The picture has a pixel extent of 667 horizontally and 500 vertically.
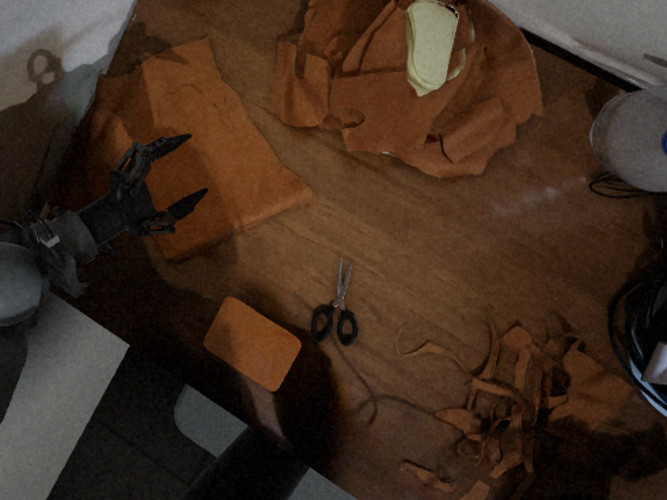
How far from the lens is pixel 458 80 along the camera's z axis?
85.7 centimetres

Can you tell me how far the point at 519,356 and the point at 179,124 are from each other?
56.2 centimetres

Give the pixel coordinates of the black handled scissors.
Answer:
[343, 319]

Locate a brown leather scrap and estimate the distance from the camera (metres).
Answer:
[588,394], 0.930 metres

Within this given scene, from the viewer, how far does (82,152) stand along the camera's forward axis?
3.533 feet

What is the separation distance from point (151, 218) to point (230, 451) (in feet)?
1.41

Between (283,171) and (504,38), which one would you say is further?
(283,171)

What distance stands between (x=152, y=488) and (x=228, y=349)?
3.794 feet

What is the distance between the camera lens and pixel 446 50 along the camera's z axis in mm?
829

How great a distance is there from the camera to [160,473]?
2.02 m

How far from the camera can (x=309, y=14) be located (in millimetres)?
925

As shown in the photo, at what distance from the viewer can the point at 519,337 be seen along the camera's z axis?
37.47 inches

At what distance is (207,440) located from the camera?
167.2 cm

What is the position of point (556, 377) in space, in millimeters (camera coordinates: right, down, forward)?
(281, 160, 940)

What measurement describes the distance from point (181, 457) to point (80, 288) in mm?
1305

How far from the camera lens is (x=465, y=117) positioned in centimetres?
87.7

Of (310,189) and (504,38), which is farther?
(310,189)

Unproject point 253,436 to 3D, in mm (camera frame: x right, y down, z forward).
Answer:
(-131, 304, 1195)

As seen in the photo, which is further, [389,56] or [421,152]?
[421,152]
